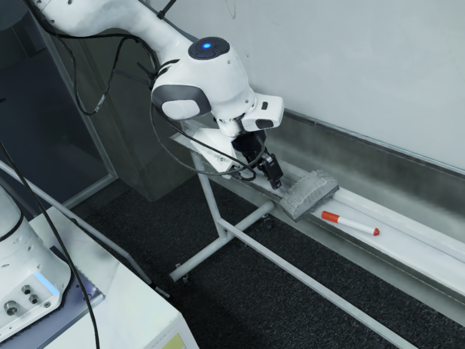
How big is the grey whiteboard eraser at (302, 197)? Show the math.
Physical size ≈ 14.0 cm
Endpoints: (284, 212), (331, 175)
Size in the image = sqrt((331 - 284)^2 + (212 - 175)^2) = 60 px
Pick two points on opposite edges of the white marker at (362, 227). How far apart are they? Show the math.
Physical size ≈ 9.5 cm
Endpoints: (337, 219), (379, 233)
Size in the image = sqrt((379 - 337)^2 + (233 - 219)^2) = 44 px
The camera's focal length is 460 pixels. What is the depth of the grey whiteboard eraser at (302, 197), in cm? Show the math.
Distance from the camera = focal length * physical size / size in the image = 460 * 14.0 / 60 = 107.3 cm
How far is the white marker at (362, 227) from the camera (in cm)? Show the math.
Distance from the camera = focal length * physical size / size in the image = 460 * 9.5 / 44 = 99.3 cm
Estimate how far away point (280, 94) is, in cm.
103.1
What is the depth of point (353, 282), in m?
1.714
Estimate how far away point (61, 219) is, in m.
1.227
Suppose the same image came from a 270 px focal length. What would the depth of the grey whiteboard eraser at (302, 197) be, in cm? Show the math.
Distance from the camera = focal length * physical size / size in the image = 270 * 14.0 / 60 = 63.0 cm
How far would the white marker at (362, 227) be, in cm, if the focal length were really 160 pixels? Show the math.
Distance from the camera = focal length * physical size / size in the image = 160 * 9.5 / 44 = 34.5 cm
